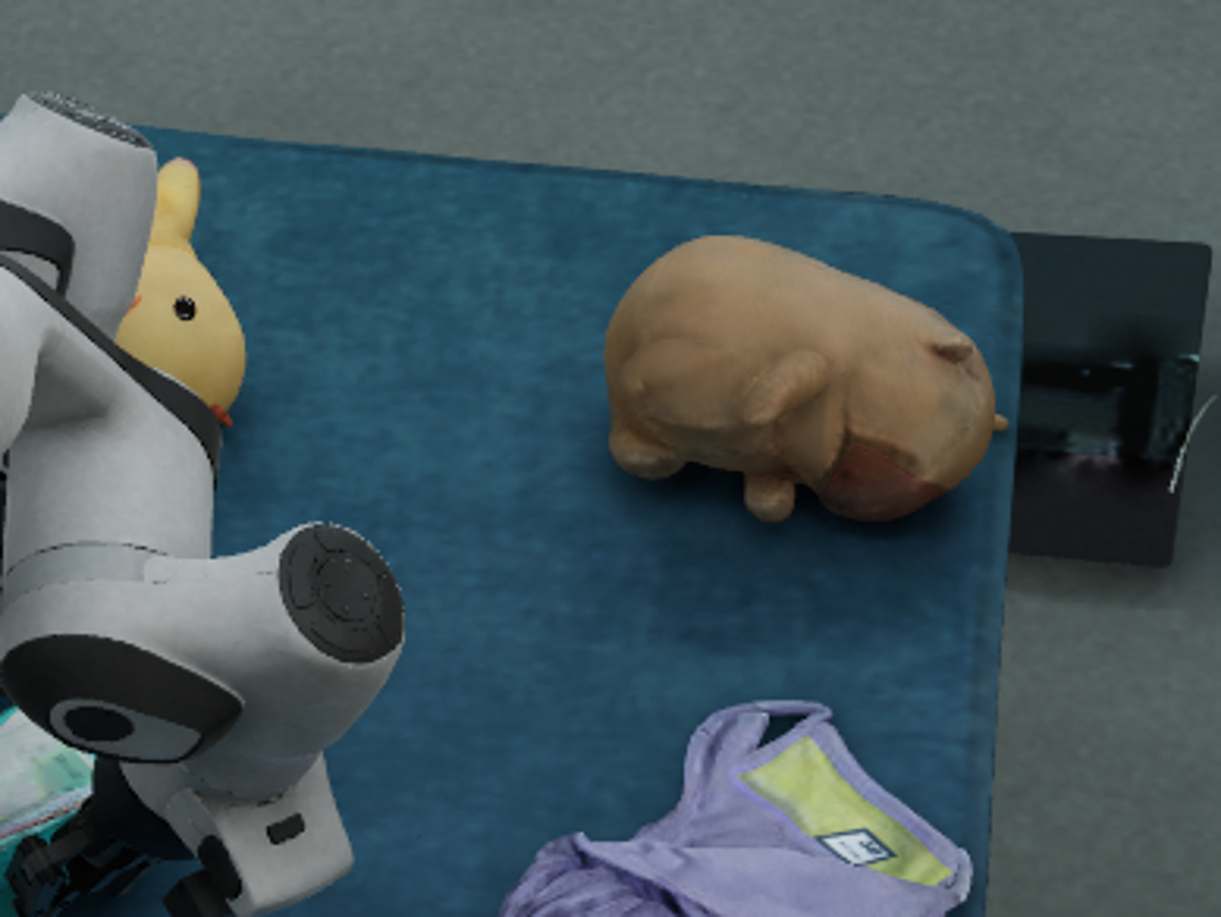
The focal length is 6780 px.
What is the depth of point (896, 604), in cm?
354.9
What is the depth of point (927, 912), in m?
3.351
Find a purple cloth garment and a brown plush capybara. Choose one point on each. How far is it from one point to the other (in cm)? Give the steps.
Purple cloth garment: at (795, 887), depth: about 334.4 cm
Brown plush capybara: at (883, 375), depth: about 354.5 cm
Gap across the image: about 26.1 cm
Depth gap = 354.5 - 334.4 = 20.1 cm
Straight-line distance = sqrt(gap across the image^2 + depth gap^2) = sqrt(26.1^2 + 20.1^2) = 32.9 cm
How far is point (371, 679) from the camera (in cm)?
309.3
